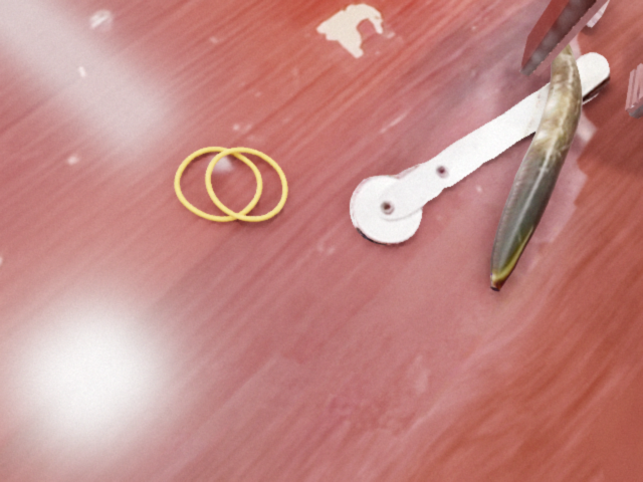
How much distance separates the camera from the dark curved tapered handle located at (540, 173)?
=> 247 mm
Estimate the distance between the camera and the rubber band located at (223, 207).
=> 228 mm
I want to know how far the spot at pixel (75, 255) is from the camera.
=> 219 mm
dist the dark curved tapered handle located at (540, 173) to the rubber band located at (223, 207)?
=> 132 mm
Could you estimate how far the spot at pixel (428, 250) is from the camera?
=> 244 mm
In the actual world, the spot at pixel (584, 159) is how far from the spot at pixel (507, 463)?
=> 142 mm
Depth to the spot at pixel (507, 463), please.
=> 222 mm
